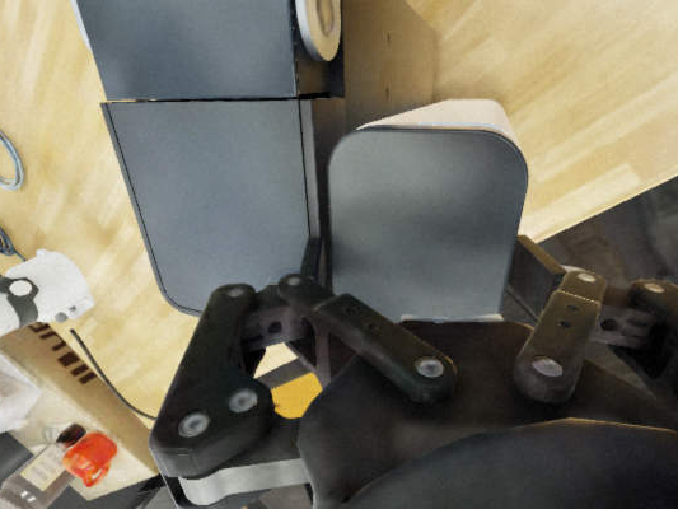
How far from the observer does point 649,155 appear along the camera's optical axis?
332mm

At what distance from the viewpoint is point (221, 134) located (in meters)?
0.154

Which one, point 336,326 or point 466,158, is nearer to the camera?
point 336,326

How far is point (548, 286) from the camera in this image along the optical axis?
12.2 centimetres

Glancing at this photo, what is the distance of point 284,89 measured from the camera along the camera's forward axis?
0.134 metres

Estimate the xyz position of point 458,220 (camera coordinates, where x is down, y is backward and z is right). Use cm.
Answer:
(-1.3, -12.9, 4.7)

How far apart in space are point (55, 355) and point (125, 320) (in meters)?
0.455

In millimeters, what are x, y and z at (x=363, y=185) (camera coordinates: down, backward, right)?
(-28, -138, 10)

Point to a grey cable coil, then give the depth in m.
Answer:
[9,146], 0.736 m

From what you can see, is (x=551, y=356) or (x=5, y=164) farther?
(x=5, y=164)

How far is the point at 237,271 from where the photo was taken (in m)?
0.188

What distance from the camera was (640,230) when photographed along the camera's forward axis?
3.186ft

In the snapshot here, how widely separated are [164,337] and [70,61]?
58.1cm

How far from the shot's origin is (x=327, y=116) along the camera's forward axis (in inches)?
5.75

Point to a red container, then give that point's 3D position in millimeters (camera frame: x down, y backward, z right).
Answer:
(93, 456), at (584, -1004, -709)

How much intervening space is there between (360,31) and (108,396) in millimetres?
1351

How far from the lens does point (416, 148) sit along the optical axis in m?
0.124

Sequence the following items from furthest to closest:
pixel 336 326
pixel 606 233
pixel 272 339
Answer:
pixel 606 233
pixel 272 339
pixel 336 326

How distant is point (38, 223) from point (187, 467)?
3.380 feet
